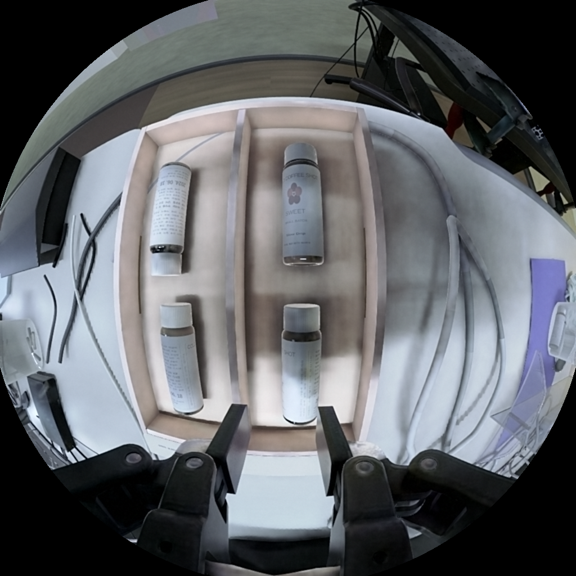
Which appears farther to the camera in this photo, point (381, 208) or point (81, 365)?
point (81, 365)

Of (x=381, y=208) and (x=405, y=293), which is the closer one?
(x=381, y=208)

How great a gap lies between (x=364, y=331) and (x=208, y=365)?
113 millimetres

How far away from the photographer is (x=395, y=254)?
0.137m

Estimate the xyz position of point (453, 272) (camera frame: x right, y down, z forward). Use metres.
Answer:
(0.110, -0.010, 0.106)

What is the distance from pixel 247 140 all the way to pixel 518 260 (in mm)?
324

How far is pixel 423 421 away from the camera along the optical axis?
13.9 centimetres

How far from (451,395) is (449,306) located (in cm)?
11.7

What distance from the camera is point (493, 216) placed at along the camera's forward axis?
0.447ft

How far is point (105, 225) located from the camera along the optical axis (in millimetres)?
138

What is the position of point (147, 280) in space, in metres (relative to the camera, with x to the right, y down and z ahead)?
(-0.107, -0.005, 0.132)

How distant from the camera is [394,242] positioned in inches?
5.41

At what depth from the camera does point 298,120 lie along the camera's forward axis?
0.389ft

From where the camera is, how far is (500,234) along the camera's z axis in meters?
0.136

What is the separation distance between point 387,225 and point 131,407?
0.287 meters

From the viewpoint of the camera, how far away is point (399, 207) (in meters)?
0.137
